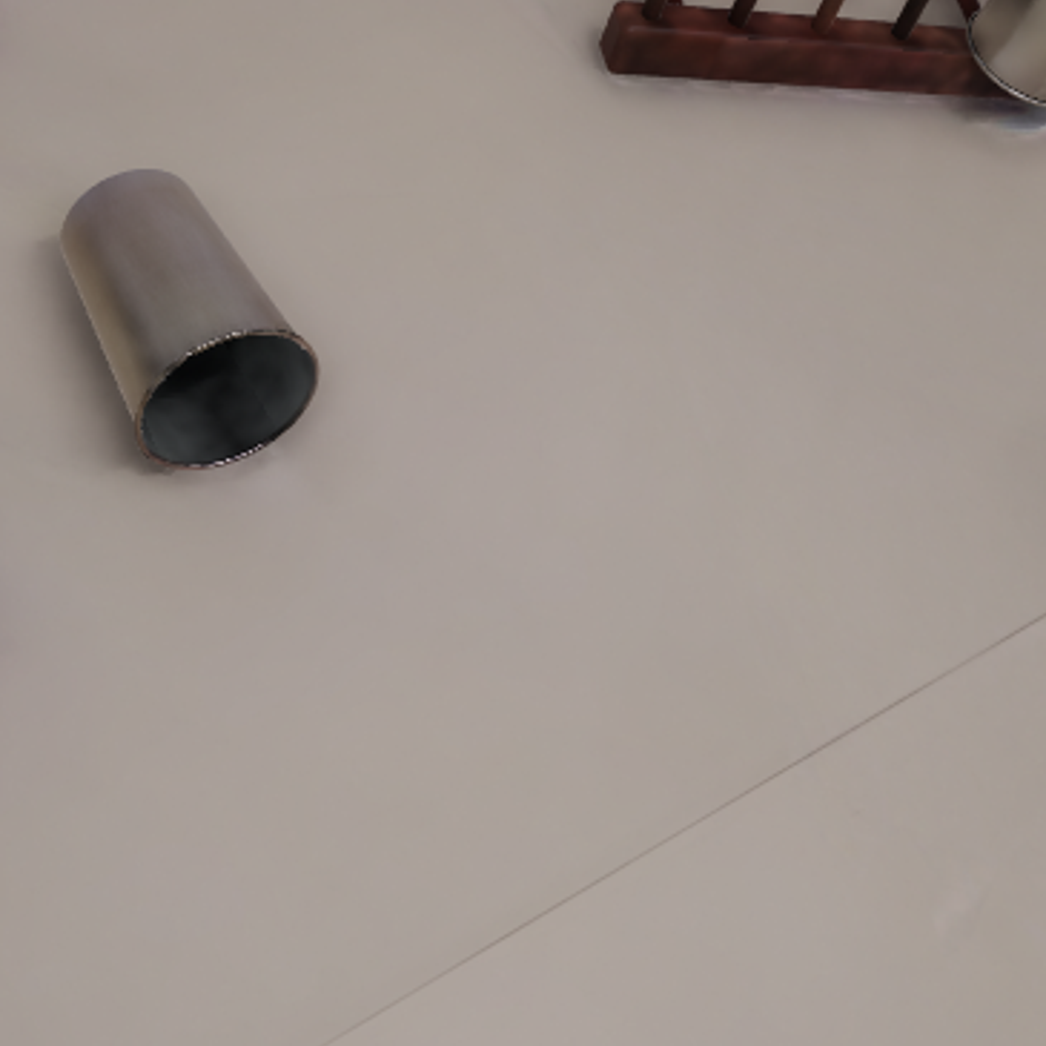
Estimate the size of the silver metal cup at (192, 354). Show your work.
True size ≈ 9.6 cm
Endpoints: (77, 201), (263, 448)
Size in the image = √((263 − 77)² + (448 − 201)²) = 309 px
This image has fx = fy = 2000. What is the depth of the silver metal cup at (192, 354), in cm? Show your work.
Depth = focal length × true size / size in the image = 2000 × 9.6 / 309 = 62.1 cm
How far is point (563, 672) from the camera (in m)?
0.636
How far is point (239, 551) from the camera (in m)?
0.624
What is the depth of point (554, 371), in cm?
70.5
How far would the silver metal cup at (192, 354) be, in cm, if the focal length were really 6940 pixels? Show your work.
Depth = focal length × true size / size in the image = 6940 × 9.6 / 309 = 215.6 cm
